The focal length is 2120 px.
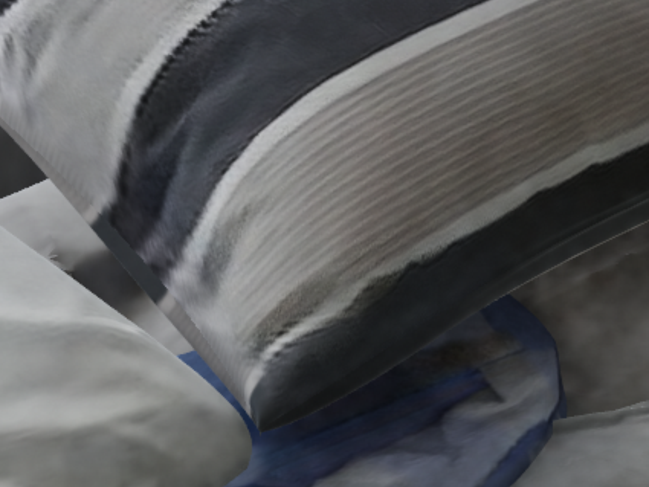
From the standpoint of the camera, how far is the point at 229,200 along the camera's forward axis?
96.4cm

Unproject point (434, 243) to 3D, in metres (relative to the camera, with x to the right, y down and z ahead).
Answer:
(0.050, 0.000, 0.964)

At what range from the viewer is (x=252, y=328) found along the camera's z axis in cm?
93.3

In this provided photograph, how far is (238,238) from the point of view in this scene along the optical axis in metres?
0.95

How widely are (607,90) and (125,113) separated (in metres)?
0.24

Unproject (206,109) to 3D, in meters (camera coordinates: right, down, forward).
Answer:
(-0.054, -0.062, 0.985)

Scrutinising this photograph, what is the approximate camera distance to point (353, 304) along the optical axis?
3.079 ft

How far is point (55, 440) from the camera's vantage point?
86.7 centimetres

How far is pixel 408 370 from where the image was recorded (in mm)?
1080

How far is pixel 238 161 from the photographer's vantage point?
0.97 metres

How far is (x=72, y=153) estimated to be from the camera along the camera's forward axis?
3.362ft

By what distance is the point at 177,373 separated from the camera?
915 mm

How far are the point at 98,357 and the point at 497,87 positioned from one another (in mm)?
240

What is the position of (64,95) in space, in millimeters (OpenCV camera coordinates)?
(-125, -71, 1024)

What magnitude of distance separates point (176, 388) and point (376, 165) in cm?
14.1
